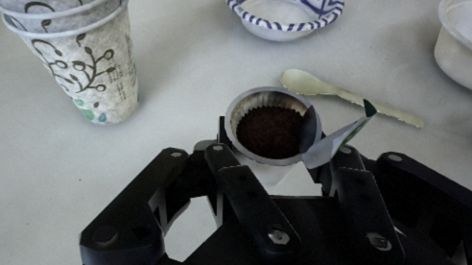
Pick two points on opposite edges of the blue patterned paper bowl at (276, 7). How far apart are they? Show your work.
Physical size ≈ 14.2 cm
Opposite edges: (227, 4), (344, 4)
Size in pixels = 344 − 227 = 117 px
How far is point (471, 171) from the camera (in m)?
0.24
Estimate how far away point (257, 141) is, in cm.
14.8
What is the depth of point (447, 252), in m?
0.10
